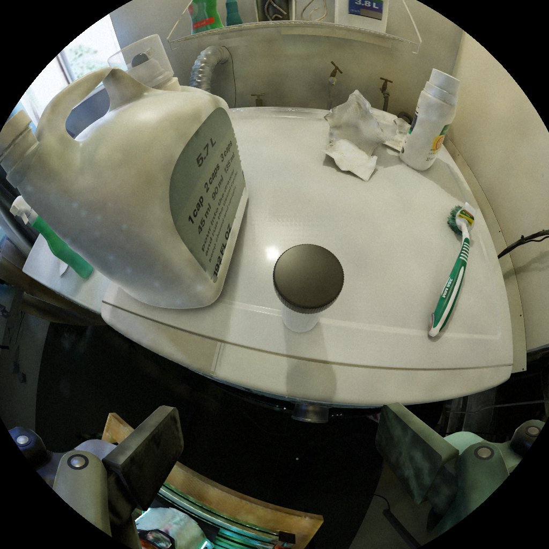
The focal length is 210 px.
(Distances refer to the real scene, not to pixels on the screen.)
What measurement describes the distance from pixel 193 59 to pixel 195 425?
1873 mm

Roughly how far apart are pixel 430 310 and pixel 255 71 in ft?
3.21

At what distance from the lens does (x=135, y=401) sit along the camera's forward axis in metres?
1.04

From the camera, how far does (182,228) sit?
0.15 m

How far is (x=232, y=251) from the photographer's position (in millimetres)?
280

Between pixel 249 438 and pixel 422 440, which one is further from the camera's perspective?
pixel 249 438

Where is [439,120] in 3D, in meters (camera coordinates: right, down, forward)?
(0.307, -0.287, 0.236)

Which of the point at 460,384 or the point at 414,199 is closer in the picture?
the point at 460,384

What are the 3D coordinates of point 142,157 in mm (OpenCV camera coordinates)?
(-84, -74, 103)

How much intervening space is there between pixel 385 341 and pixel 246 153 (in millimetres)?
412

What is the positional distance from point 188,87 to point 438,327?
41.2 centimetres

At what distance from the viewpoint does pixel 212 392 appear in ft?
3.54

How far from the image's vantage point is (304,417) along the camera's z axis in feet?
0.75

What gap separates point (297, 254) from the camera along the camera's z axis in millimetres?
147

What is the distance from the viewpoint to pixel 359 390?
0.635 ft

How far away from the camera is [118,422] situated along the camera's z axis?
1.184ft

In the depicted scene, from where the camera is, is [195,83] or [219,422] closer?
[195,83]
